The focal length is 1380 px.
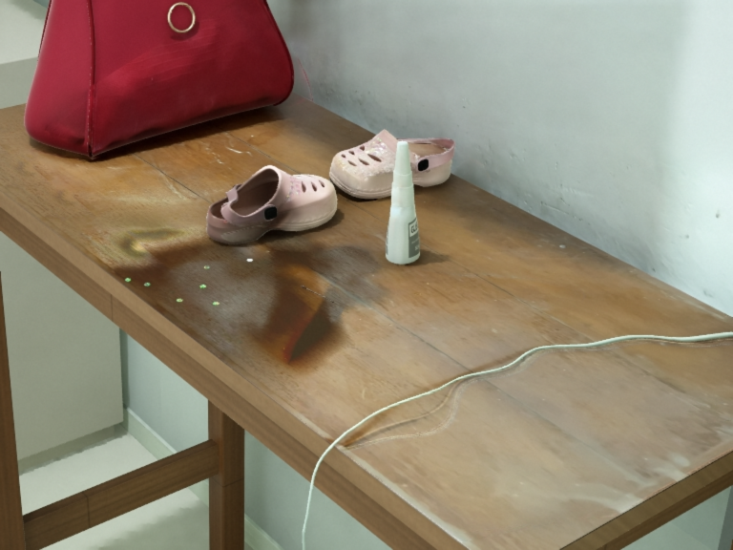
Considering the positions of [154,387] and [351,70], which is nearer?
[351,70]

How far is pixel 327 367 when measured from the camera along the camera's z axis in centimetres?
127.1

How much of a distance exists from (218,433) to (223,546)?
0.223 meters

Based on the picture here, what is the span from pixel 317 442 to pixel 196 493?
1.392 meters

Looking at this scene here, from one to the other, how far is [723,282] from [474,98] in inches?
15.51

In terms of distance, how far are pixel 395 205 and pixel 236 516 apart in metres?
1.012

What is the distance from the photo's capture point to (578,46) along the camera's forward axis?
1.490m

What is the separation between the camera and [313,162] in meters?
1.676

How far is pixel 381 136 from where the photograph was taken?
5.256 ft

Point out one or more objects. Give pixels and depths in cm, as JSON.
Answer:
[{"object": "white cable", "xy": [685, 340], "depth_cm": 133.5}, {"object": "pink foam clog", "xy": [266, 202], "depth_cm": 154.1}, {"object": "glue bottle", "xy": [404, 216], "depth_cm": 142.7}]

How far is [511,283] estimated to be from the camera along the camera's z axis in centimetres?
143.0

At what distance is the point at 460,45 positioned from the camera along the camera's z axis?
164.0 cm

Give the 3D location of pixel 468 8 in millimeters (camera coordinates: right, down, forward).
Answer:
(119, -311, 1613)

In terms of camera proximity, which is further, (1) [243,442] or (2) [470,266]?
(1) [243,442]

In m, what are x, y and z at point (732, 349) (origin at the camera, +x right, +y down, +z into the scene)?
(0.353, 0.072, 1.332)

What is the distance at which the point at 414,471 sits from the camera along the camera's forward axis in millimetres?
1136

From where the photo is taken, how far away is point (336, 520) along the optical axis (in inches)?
85.33

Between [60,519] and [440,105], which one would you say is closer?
[440,105]
